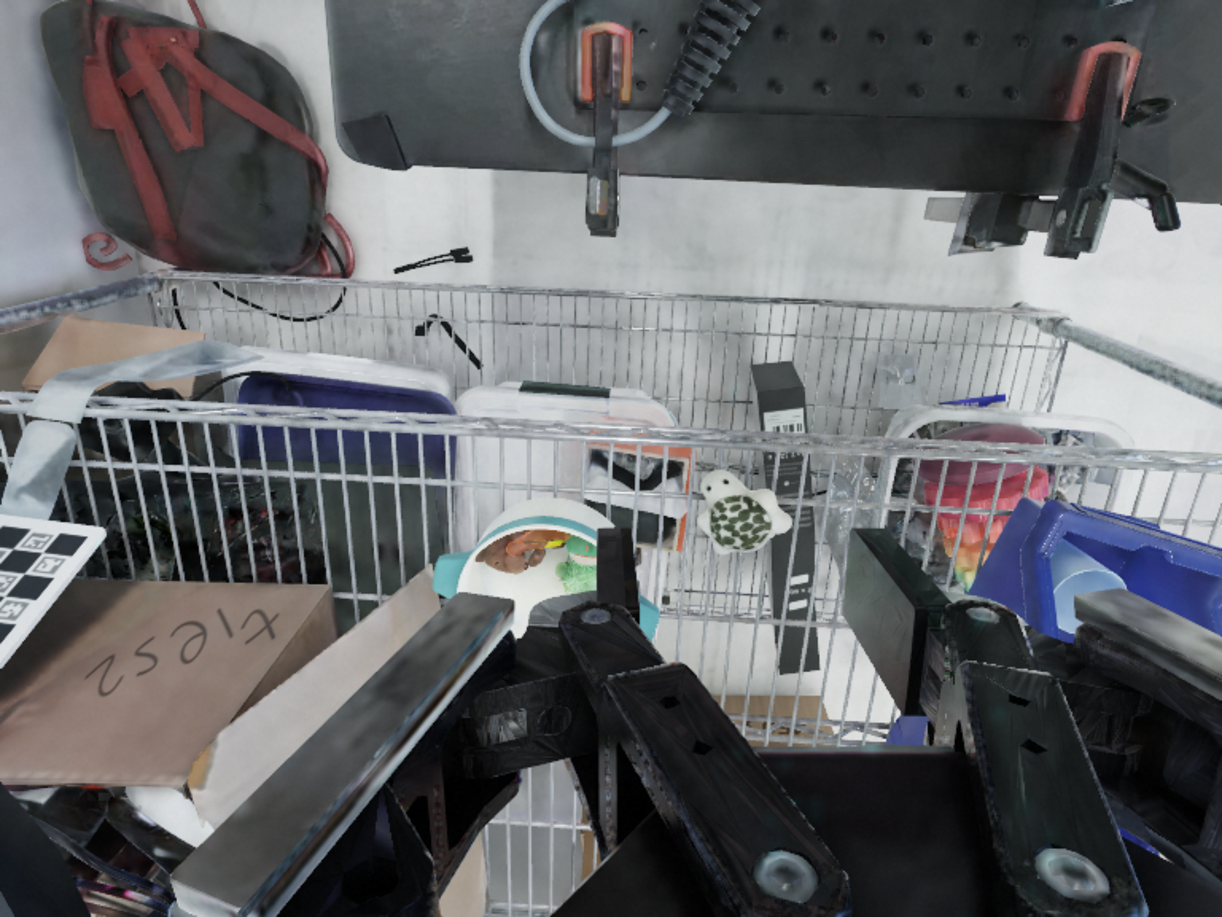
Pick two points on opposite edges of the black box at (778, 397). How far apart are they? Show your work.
True span ≈ 7.1 cm
Opposite edges: (752, 400), (804, 396)
Span in pixels = √((804 − 752)² + (400 − 396)²) = 52 px
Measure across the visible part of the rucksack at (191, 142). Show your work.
True span ≈ 33.3 cm
Opposite edges: (76, 173), (310, 111)
Span in pixels = √((310 − 76)² + (173 − 111)²) = 242 px
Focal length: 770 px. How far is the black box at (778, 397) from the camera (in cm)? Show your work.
Distance from the camera = focal length × true span / span in pixels = 770 × 7.1 / 52 = 105.1 cm
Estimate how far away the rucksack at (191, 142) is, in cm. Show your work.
Distance from the camera = focal length × true span / span in pixels = 770 × 33.3 / 242 = 106.0 cm
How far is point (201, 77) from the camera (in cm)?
103.7
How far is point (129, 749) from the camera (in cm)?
44.7
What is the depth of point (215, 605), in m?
0.581
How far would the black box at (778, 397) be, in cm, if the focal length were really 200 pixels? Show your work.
Distance from the camera = focal length × true span / span in pixels = 200 × 7.1 / 52 = 27.3 cm
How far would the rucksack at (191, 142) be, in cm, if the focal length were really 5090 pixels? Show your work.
Distance from the camera = focal length × true span / span in pixels = 5090 × 33.3 / 242 = 700.4 cm
